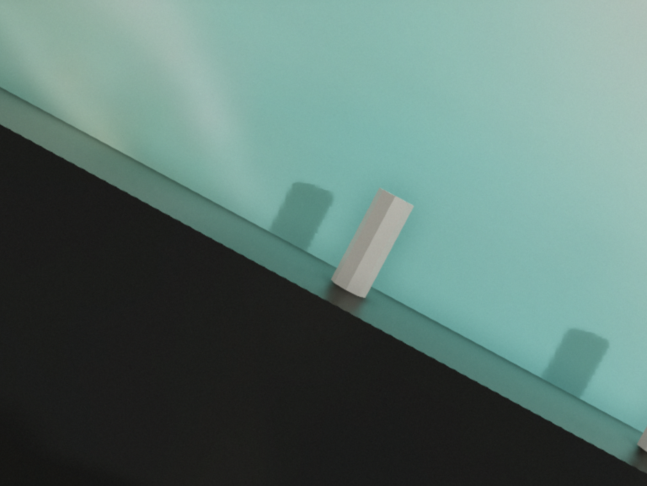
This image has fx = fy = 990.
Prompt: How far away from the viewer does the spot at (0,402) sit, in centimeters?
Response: Approx. 14.5 cm

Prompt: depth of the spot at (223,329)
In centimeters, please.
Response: Approx. 14.0 cm

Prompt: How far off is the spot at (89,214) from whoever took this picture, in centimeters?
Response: Approx. 14.2 cm

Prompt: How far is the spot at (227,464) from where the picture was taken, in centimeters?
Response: Approx. 14.1 cm

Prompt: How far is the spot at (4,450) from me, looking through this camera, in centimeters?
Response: Approx. 14.5 cm

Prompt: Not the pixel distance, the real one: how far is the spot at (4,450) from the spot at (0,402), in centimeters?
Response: Approx. 0.7 cm

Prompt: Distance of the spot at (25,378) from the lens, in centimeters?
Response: Approx. 14.4 cm

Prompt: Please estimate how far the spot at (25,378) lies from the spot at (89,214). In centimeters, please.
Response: Approx. 2.5 cm

